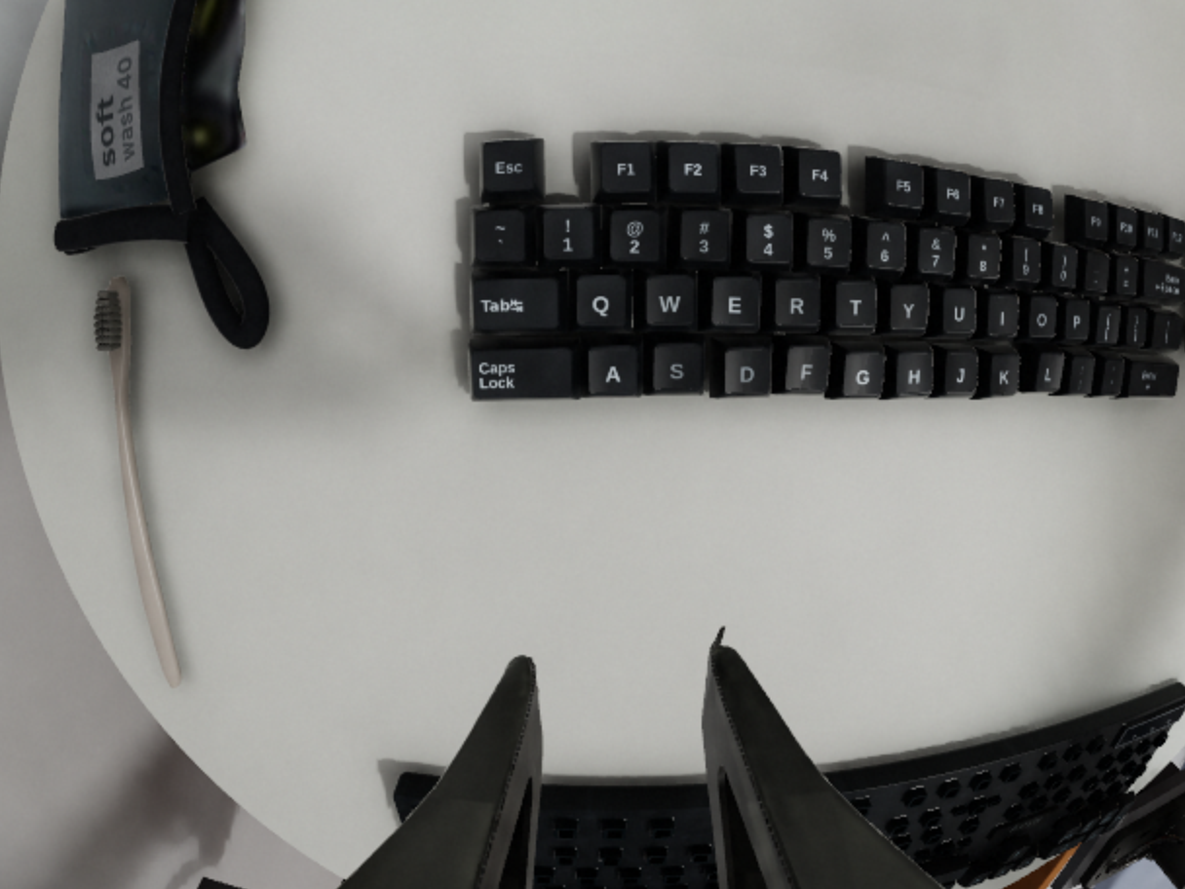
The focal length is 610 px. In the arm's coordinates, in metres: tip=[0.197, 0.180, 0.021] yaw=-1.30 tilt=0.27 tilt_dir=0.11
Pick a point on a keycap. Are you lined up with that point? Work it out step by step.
Keycap: pixel (702, 242)
Where the gripper would land: (605, 485)
Offset right in the picture ~ 0.026 m
Offset up in the picture ~ 0.072 m
Picture right, in the arm's axes = (cos(yaw), sin(yaw)) = (cos(-1.30), sin(-1.30)) = (0.267, -0.964)
Picture up, in the arm's axes = (-sin(yaw), cos(yaw)) = (0.964, 0.267)
Move = offset right * picture right + offset up * picture up = 0.026 * (0.267, -0.964) + 0.072 * (0.964, 0.267) = (0.076, -0.006) m
New position = tip + move = (0.197, 0.180) + (0.076, -0.006) = (0.273, 0.174) m
Distance to move = sqrt(0.076**2 + (-0.006)**2) = 0.076 m
Lined up (within 0.02 m)? 0.076 >= 0.02, so no
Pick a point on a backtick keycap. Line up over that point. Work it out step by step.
Backtick keycap: pixel (494, 238)
Where the gripper would land: (605, 485)
Offset right in the picture ~ -0.029 m
Offset up in the picture ~ 0.074 m
Picture right, in the arm's axes = (cos(yaw), sin(yaw)) = (cos(-1.30), sin(-1.30)) = (0.267, -0.964)
Picture up, in the arm's axes = (-sin(yaw), cos(yaw)) = (0.964, 0.267)
Move = offset right * picture right + offset up * picture up = -0.029 * (0.267, -0.964) + 0.074 * (0.964, 0.267) = (0.064, 0.048) m
New position = tip + move = (0.197, 0.180) + (0.064, 0.048) = (0.261, 0.228) m
Distance to move = sqrt(0.064**2 + 0.048**2) = 0.080 m
Lined up to begin with (within 0.02 m)? 0.080 >= 0.02, so no
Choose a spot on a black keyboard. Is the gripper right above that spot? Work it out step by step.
Black keyboard: pixel (971, 798)
Where the gripper would land: (605, 485)
Offset right in the picture ~ 0.175 m
Offset up in the picture ~ -0.170 m
Picture right, in the arm's axes = (cos(yaw), sin(yaw)) = (cos(-1.30), sin(-1.30)) = (0.267, -0.964)
Picture up, in the arm's axes = (-sin(yaw), cos(yaw)) = (0.964, 0.267)
Move = offset right * picture right + offset up * picture up = 0.175 * (0.267, -0.964) + (-0.170) * (0.964, 0.267) = (-0.117, -0.214) m
New position = tip + move = (0.197, 0.180) + (-0.117, -0.214) = (0.080, -0.034) m
Distance to move = sqrt((-0.117)**2 + (-0.214)**2) = 0.244 m
Lined up (within 0.02 m)? 0.244 >= 0.02, so no
